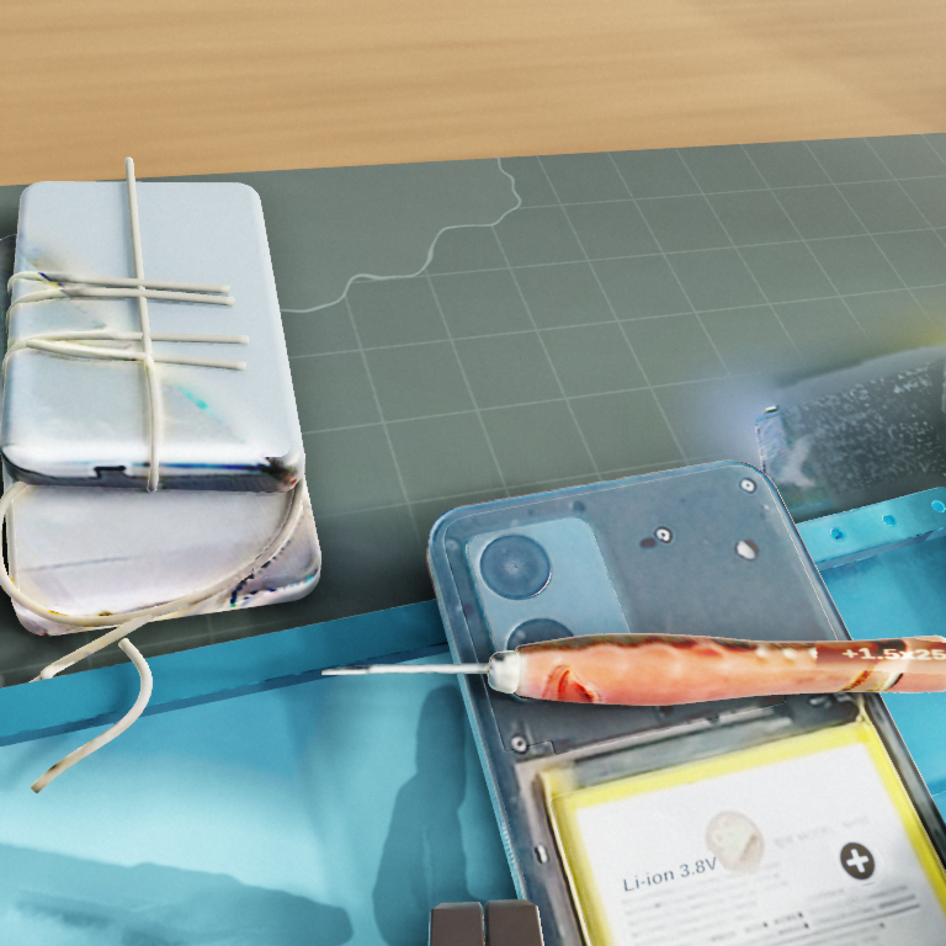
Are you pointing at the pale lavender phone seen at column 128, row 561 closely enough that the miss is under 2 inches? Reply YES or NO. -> NO
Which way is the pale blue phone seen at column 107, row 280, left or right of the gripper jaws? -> Left, I think.
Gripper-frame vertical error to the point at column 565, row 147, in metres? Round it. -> The up/down move of the end effector in its own frame that lines it up with the point at column 565, row 147 is 0.11 metres up.
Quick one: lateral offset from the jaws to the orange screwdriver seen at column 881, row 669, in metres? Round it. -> Estimate: 0.07 metres to the right.
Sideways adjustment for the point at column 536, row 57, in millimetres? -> Roughly 28 millimetres to the right.
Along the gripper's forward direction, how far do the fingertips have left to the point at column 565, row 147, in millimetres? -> The point at column 565, row 147 is 211 millimetres ahead.
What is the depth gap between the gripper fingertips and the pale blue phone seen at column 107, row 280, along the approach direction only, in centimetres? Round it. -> Around 10 centimetres to go.
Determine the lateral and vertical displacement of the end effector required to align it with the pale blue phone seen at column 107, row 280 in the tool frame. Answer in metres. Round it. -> It's 0.08 metres to the left and 0.09 metres up.
